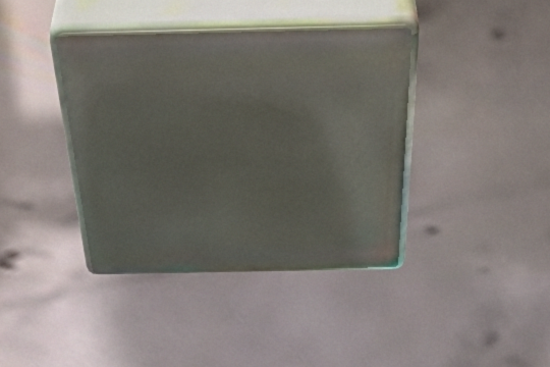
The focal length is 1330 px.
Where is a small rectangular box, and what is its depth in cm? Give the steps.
Pixel: (266, 13)
Edges: (51, 25), (418, 25)
Size in the image = 418 − 51 = 367 px
Actual size ≈ 3.6 cm
Depth = focal length × actual size ÷ size in the image = 1330 × 3.6 ÷ 367 = 13.0 cm
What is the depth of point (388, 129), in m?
0.138
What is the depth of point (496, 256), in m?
0.253
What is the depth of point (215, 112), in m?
0.137
